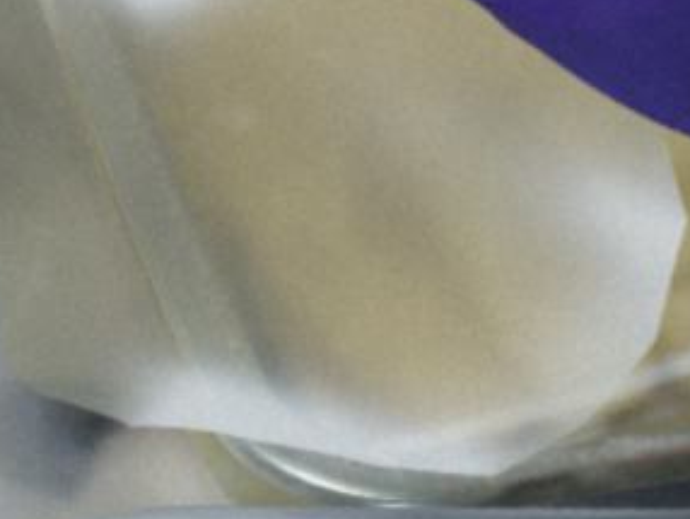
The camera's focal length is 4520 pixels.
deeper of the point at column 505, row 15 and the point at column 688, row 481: The point at column 688, row 481
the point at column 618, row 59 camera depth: 390 millimeters
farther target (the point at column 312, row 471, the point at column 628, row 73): The point at column 312, row 471
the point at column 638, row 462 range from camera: 748 millimeters
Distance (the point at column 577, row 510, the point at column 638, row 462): 20 millimeters
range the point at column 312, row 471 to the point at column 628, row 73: 358 millimeters
